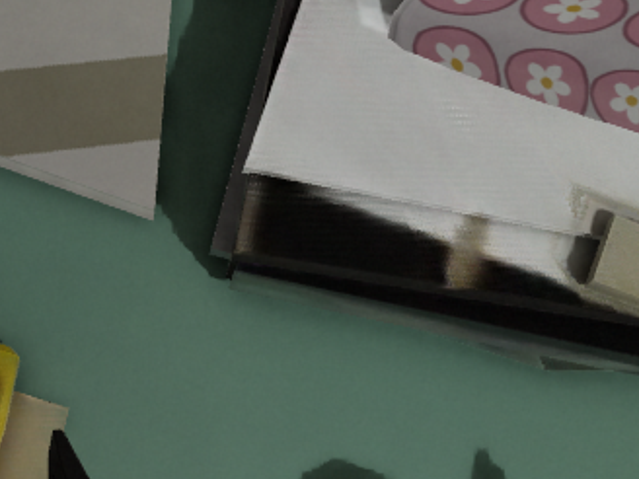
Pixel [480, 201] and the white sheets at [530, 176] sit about 27 mm from each other.
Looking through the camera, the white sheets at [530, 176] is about 643 mm away.
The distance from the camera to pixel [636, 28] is 618 mm.
